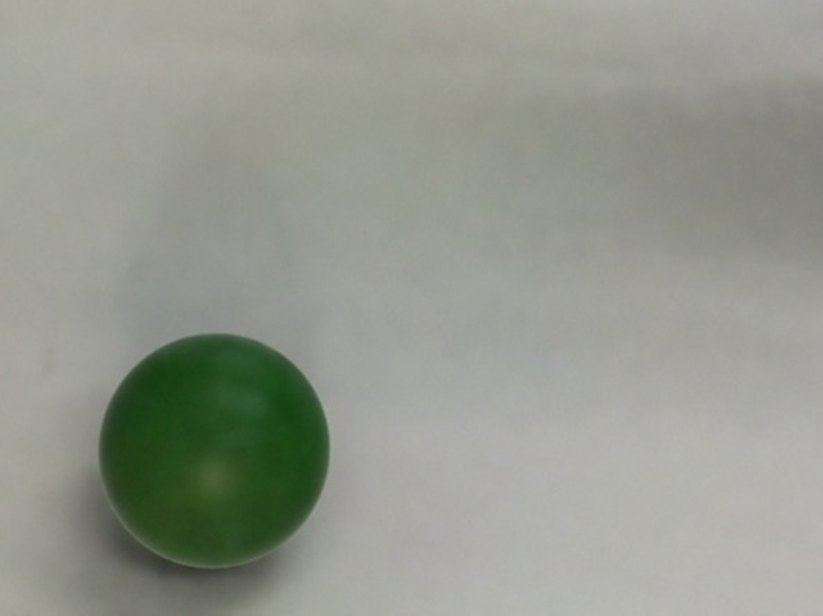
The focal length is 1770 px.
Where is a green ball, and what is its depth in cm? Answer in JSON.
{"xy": [239, 429], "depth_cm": 32.0}
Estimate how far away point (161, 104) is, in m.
0.48
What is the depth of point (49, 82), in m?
0.48
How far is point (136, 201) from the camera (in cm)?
44.2
